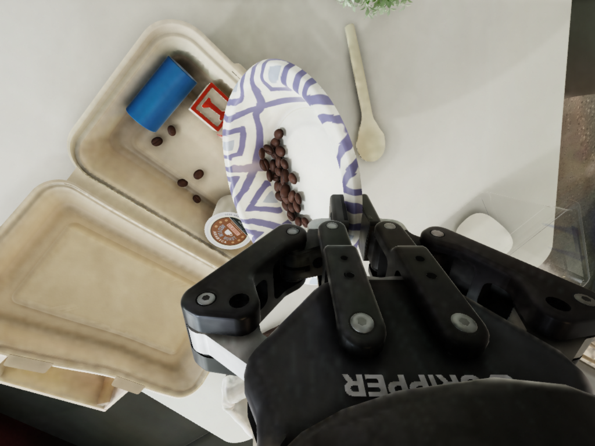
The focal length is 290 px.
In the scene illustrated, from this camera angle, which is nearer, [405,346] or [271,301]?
[405,346]

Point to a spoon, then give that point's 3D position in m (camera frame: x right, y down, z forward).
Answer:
[373,135], at (0.094, -0.107, 0.351)

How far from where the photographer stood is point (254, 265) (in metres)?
0.10

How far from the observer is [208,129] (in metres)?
0.29

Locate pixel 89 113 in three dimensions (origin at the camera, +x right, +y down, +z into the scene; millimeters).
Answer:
(-165, -87, 228)

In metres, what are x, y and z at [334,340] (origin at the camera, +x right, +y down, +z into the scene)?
(0.010, 0.031, 0.075)

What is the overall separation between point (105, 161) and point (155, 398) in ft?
1.28

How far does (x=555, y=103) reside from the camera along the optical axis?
1.351ft

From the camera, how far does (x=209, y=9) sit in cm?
25.4

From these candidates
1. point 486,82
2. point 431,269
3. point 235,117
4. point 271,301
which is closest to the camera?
point 431,269

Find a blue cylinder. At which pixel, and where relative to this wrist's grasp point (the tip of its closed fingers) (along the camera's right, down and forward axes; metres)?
[144, 107], offset (-0.159, -0.091, 0.077)

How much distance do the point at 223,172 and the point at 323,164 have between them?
15.2 cm

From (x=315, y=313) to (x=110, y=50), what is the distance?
29.3 centimetres

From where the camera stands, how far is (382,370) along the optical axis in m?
0.07

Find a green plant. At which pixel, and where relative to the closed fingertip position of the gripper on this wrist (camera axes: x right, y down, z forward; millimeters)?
(387, 2), offset (40, -159, 47)

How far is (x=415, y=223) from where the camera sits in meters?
0.44

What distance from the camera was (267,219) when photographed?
0.829 feet

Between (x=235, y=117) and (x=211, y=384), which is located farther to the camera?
(x=211, y=384)

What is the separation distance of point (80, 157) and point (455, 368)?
29.9 centimetres

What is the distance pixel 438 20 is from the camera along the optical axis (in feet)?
1.03
